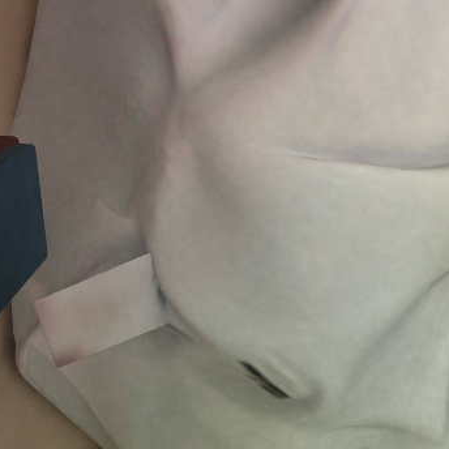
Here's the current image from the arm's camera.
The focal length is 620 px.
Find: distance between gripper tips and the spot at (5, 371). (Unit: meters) Roughly 0.239 m.
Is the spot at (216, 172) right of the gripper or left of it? Left.
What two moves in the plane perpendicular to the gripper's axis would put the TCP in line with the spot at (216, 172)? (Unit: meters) Left by 0.025 m, then down by 0.028 m.
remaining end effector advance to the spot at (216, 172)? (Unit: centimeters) Roughly 9.4 cm.
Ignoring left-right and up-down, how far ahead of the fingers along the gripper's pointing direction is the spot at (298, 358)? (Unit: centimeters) Roughly 7.5 cm.
